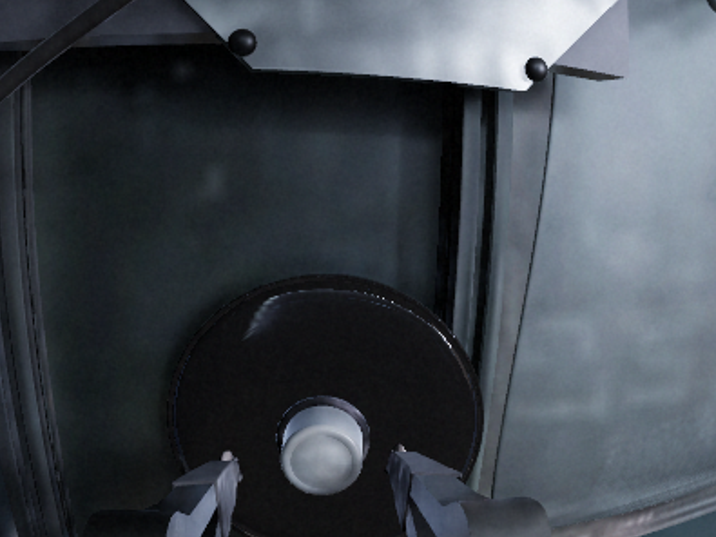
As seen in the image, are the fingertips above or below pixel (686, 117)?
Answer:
below
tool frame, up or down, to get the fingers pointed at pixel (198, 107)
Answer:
up
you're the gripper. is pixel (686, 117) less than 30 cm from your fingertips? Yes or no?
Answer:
yes
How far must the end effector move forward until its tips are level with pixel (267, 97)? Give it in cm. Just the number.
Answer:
2.8
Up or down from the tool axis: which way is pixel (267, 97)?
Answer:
up
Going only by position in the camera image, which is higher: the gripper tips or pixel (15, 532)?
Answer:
the gripper tips
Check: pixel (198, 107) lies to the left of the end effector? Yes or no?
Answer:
yes
